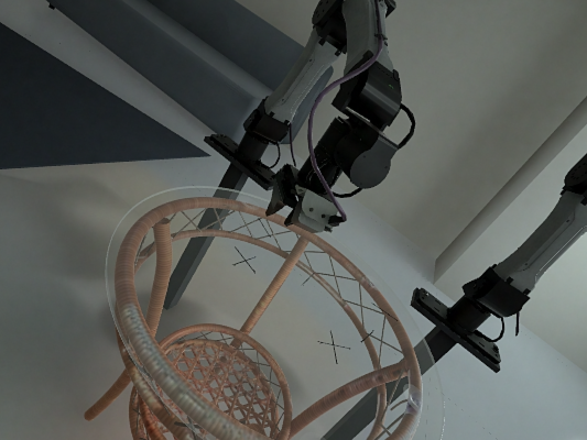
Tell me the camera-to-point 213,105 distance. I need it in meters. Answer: 2.355 m
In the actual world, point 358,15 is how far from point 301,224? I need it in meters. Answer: 0.350 m
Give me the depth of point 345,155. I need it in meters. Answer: 0.448 m
